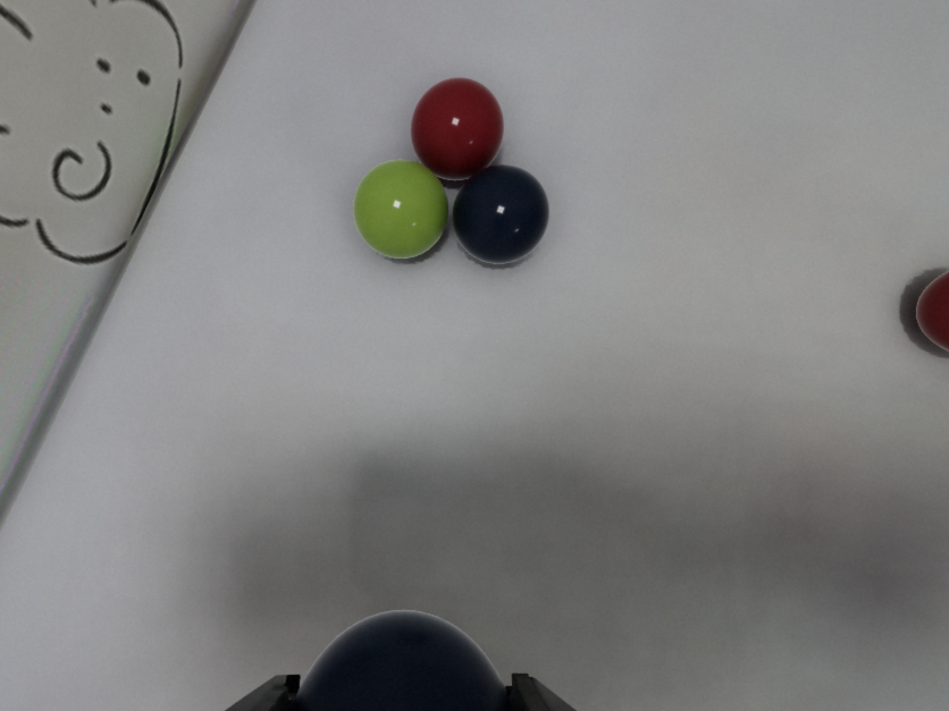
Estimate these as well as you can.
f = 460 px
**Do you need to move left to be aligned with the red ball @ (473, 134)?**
Nope.

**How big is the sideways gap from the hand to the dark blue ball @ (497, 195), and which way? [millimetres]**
About 30 mm right.

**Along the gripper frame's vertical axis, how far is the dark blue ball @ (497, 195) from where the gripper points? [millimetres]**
The up/down offset of the dark blue ball @ (497, 195) from the tool axis, in the end effector's frame, is 111 mm up.

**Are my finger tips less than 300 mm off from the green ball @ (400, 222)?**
Yep.

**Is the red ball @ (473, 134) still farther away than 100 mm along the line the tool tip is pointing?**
Nope.

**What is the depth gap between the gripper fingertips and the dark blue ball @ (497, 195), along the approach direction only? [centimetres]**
Still 7.7 cm.

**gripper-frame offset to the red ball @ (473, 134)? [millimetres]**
It's 23 mm right, 134 mm up and 84 mm forward in the gripper's frame.

